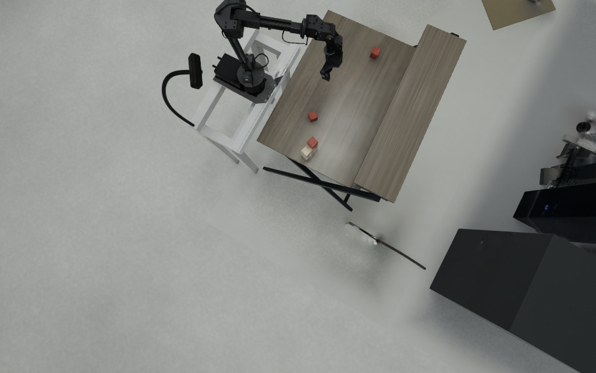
[INFO] sensor-to-point at (272, 46) distance: 1170 millimetres.
[INFO] the point at (336, 43) to the point at (227, 83) dist: 504 millimetres.
[INFO] closer to camera (the point at (227, 83) vs the point at (336, 43)): The point at (336, 43).
[INFO] the point at (254, 67) vs the point at (236, 25) nearer: The point at (236, 25).
